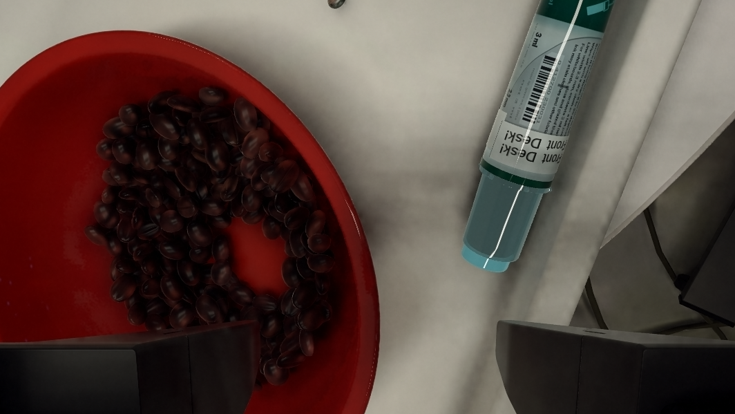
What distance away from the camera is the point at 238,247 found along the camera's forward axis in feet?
0.854

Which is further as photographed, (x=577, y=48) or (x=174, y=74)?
(x=174, y=74)

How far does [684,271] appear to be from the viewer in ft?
2.979

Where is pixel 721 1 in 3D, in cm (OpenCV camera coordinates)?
(10.2, -5.9, 19.3)

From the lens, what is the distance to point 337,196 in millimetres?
183

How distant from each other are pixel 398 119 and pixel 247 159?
2.15 inches

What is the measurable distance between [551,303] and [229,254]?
126 mm

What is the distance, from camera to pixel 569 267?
0.641 feet

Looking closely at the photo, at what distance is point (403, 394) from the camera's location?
0.255m

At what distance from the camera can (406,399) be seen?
10.06 inches

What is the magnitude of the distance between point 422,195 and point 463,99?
0.119 feet

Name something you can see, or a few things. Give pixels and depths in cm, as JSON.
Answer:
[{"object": "marker", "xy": [535, 113], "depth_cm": 19.3}]

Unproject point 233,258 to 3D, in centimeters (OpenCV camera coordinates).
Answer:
(-5.2, 2.0, 26.2)

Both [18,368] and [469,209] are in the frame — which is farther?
[469,209]

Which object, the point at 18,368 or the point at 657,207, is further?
the point at 657,207

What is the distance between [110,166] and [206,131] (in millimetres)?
46

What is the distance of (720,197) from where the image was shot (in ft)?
2.859

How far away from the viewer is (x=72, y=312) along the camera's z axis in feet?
0.884
